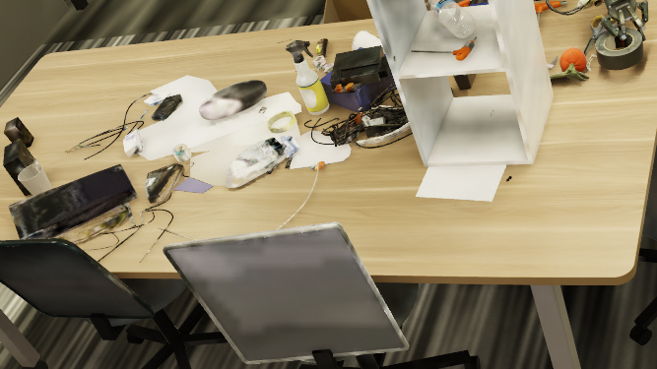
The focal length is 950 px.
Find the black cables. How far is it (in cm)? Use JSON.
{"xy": [394, 129], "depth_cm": 281.5}
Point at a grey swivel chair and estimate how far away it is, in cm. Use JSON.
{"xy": [313, 289], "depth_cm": 236.0}
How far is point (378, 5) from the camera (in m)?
2.34
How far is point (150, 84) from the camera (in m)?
3.49
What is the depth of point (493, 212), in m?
2.45
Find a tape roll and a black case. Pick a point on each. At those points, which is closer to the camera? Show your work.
Tape roll: at (610, 43), depth ≈ 269.0 cm
Black case: at (34, 219), depth ≈ 299.4 cm
Depths: 269.0 < 299.4
Answer: tape roll
